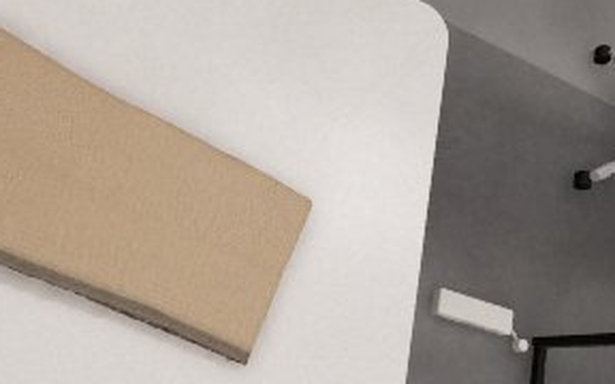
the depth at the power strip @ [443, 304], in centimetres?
Roughly 148 cm from the viewpoint.
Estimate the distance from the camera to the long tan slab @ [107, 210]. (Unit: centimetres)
Depth: 47 cm.
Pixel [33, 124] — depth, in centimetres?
I'd estimate 46 cm.
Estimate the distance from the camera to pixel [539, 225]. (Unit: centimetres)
Depth: 173 cm.
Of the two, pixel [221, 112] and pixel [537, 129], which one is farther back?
Pixel [537, 129] is more distant.
